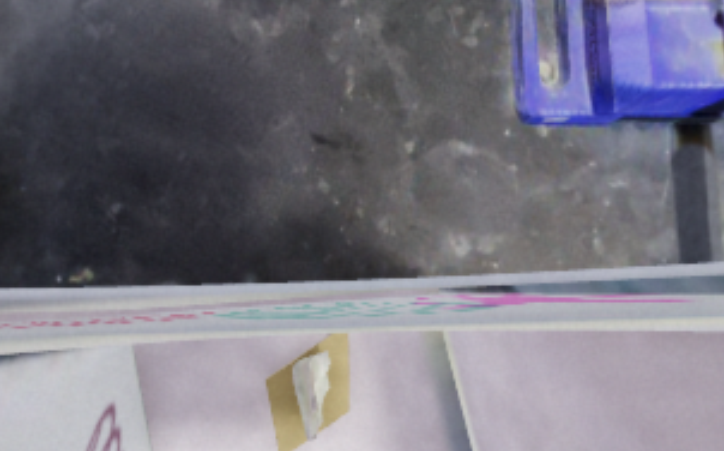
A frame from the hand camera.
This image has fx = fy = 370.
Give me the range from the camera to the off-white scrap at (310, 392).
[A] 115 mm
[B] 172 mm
A

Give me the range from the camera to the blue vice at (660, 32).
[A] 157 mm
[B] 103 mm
A

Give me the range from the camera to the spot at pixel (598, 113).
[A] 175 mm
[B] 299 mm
A

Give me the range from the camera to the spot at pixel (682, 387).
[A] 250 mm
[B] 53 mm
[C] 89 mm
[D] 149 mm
B

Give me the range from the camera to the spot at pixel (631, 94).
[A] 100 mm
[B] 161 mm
B

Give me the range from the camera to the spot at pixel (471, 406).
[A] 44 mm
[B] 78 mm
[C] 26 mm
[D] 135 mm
D

